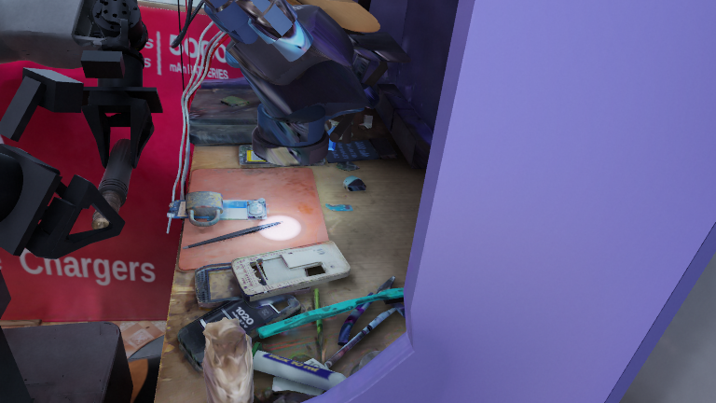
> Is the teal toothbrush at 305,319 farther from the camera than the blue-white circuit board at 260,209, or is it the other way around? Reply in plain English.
I think the blue-white circuit board.
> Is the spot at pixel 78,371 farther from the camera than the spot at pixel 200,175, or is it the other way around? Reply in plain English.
I think the spot at pixel 78,371.
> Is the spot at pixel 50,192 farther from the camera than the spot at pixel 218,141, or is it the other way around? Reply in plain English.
I think the spot at pixel 218,141.
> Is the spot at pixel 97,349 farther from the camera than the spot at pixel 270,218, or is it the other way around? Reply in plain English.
I think the spot at pixel 97,349.
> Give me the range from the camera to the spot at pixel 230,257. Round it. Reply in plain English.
The spot at pixel 230,257 sits about 62 centimetres away.
